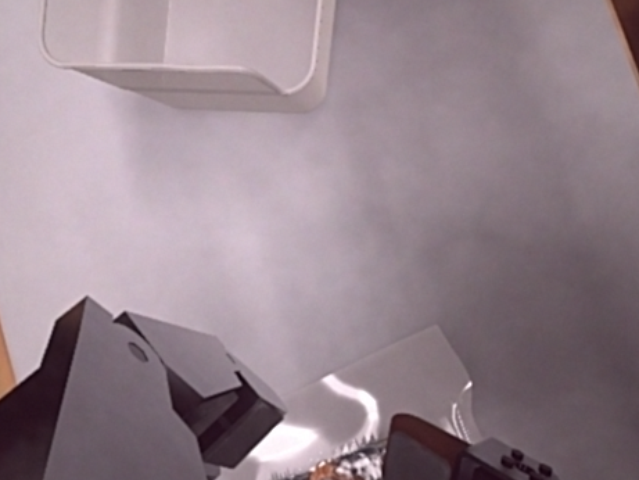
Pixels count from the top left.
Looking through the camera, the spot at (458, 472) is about 12 centimeters away.
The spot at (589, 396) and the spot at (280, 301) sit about 21 centimeters from each other.
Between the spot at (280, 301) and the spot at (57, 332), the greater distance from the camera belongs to the spot at (280, 301).
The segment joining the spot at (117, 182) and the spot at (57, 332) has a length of 27 centimeters.
